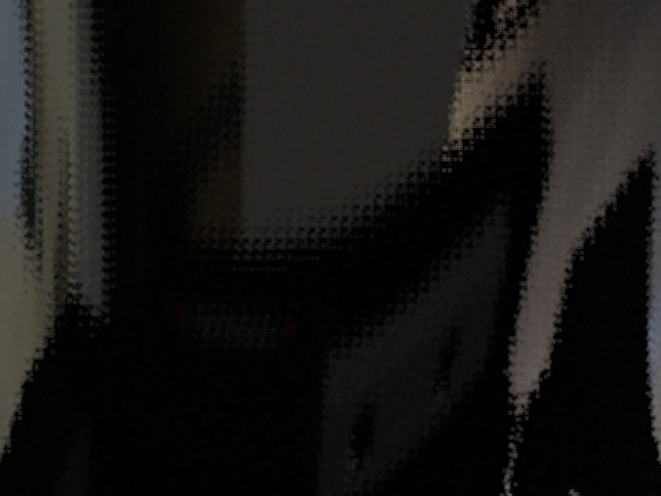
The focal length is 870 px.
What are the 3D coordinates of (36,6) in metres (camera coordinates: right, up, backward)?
(-0.010, 0.009, -0.031)

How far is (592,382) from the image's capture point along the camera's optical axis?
4.1cm

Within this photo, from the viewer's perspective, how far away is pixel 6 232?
0.037 m

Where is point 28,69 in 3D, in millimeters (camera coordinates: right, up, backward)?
(-11, 7, -33)

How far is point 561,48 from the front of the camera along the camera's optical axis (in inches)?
1.22

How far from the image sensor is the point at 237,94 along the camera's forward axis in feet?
0.103

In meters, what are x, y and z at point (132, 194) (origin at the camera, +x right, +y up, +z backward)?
(-0.008, 0.002, -0.034)

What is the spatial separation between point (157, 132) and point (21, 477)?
0.066 ft

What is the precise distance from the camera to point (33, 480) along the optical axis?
0.138 ft

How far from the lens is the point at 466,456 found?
40 mm

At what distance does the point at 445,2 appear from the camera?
0.097ft

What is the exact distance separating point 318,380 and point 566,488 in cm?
1.5

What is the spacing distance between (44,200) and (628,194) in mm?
24

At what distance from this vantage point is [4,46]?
0.032 metres

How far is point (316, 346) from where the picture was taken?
0.121 ft
